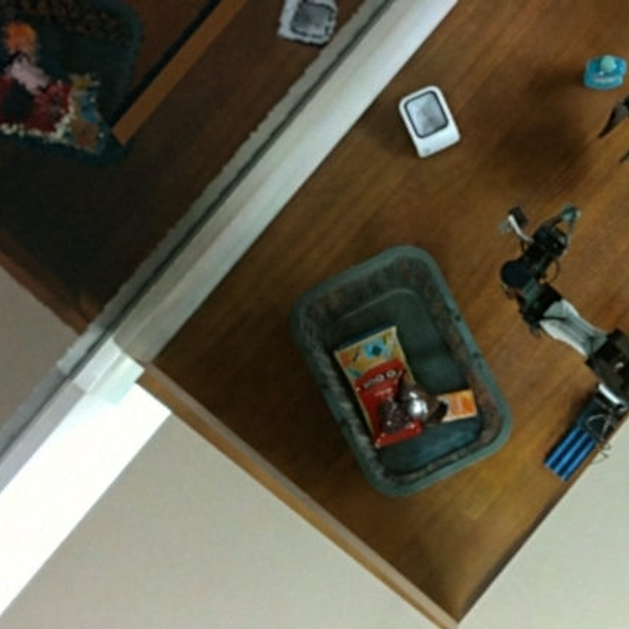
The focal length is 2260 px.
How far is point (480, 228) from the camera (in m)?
4.578
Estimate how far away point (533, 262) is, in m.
4.293
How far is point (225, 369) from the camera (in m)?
4.551
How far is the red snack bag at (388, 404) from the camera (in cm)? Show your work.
Actual span ~ 15.3 cm
Edges: (375, 366), (400, 439)
Span in pixels = sqrt((400 - 375)**2 + (439 - 366)**2) = 77 px
Depth = focal length * actual span / span in pixels = 2260 * 15.3 / 77 = 449.1 cm
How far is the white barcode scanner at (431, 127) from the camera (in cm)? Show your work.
Actual span ~ 12.4 cm
Edges: (416, 93), (441, 148)
Span in pixels = sqrt((441 - 416)**2 + (148 - 93)**2) = 60 px
Depth = focal length * actual span / span in pixels = 2260 * 12.4 / 60 = 467.1 cm
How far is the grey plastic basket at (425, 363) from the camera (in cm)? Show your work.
Actual span ~ 43.8 cm
Edges: (348, 268), (453, 473)
Span in pixels = sqrt((453 - 348)**2 + (473 - 268)**2) = 230 px
Depth = focal length * actual span / span in pixels = 2260 * 43.8 / 230 = 430.4 cm
